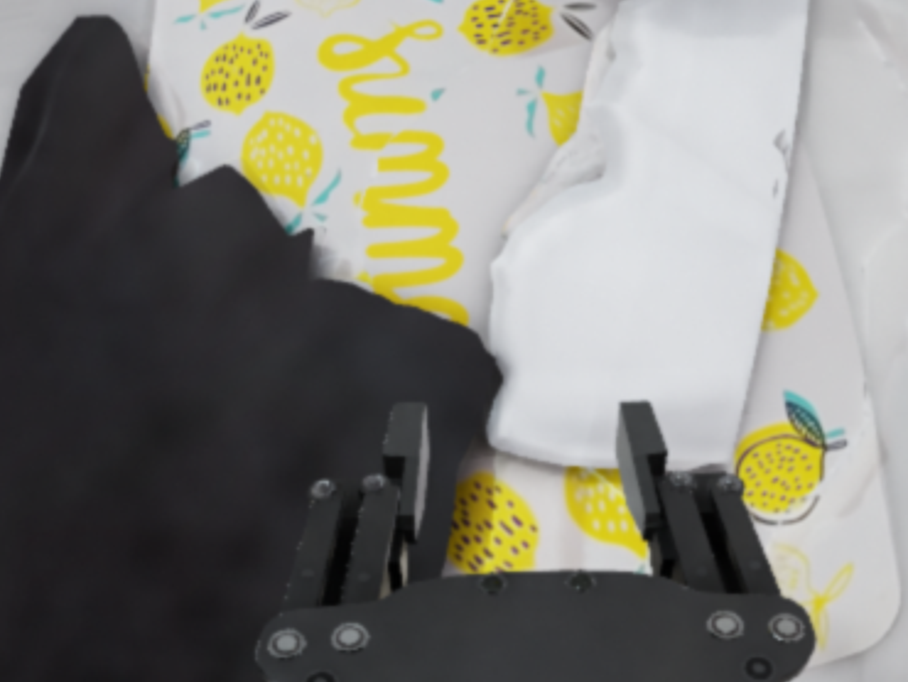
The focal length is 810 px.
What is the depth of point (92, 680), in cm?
25.6
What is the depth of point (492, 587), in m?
0.125
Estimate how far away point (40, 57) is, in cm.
37.3
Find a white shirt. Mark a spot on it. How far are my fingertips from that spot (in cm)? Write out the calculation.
Where the fingertips would meet: at (523, 436), depth ~ 18.3 cm
White shirt: at (690, 180), depth ~ 32.3 cm
Ahead = object depth - fingertip depth = 32.3 - 18.3 = 14.0 cm
Right of the fingertips ~ 8.1 cm
Down from the fingertips ~ -7.2 cm
Straight-line distance = sqrt(ahead**2 + right**2 + down**2) = sqrt(14.0**2 + 8.1**2 + (-7.2)**2) = 17.7 cm
